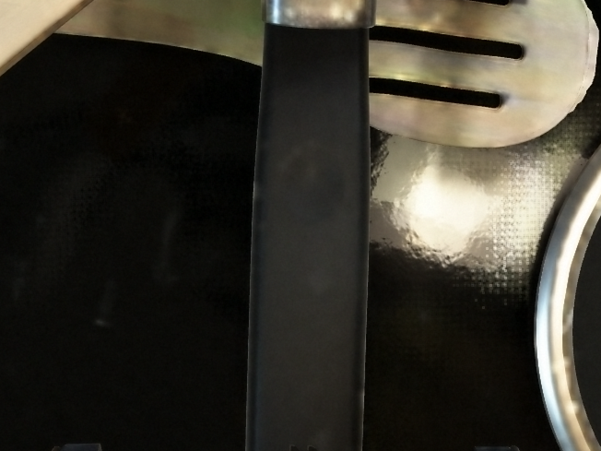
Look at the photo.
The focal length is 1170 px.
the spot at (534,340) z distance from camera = 351 millimeters.
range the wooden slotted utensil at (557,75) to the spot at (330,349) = 111 millimeters.
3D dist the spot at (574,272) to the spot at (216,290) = 109 millimeters.
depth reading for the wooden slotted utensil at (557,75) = 339 millimeters.
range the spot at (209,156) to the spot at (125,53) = 41 millimeters.
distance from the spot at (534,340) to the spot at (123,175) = 134 millimeters.
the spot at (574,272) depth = 345 millimeters.
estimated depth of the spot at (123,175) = 362 millimeters.
